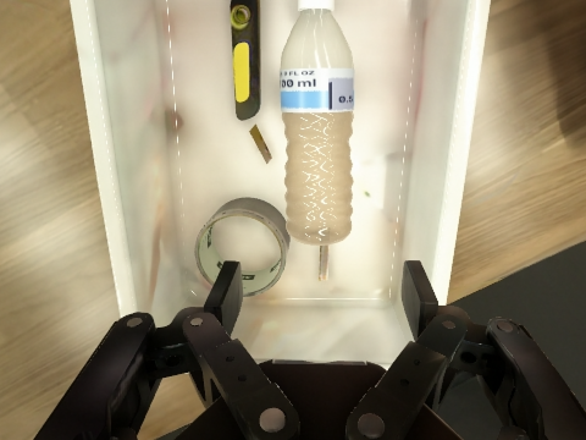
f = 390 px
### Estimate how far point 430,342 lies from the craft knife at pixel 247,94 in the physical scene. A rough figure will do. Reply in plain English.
Looks like 11 in.

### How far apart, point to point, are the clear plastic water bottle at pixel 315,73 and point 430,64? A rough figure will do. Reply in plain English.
Just about 4 in.

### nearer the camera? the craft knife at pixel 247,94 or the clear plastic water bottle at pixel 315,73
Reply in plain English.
The clear plastic water bottle is the nearer one.

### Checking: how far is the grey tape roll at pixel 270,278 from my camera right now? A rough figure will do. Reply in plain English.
Depth: 15 in.

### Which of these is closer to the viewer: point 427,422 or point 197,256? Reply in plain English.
Looks like point 427,422.

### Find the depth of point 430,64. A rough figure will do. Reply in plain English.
That's 12 in.

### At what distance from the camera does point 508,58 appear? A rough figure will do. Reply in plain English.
I'd say 13 in.

